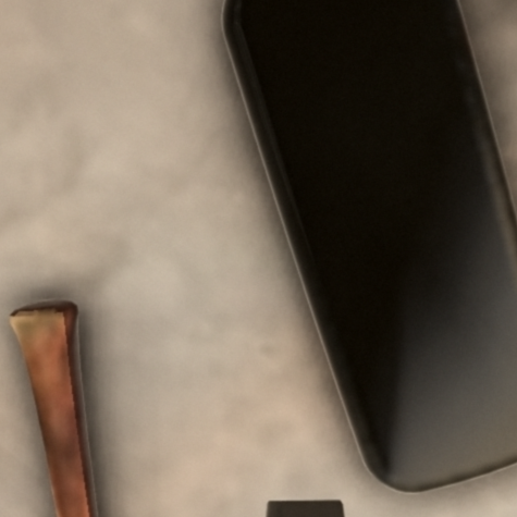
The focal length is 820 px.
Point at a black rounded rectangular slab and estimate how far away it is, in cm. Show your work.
Location: (316, 44)
Edges: (287, 238), (506, 175)
Span in pixels = sqrt((506 - 287)^2 + (238 - 175)^2) = 228 px
Actual span ≈ 4.5 cm
Depth = focal length * actual span / span in pixels = 820 * 4.5 / 228 = 16.2 cm
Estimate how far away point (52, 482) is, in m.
0.178
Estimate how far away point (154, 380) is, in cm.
18.3
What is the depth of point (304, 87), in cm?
15.7
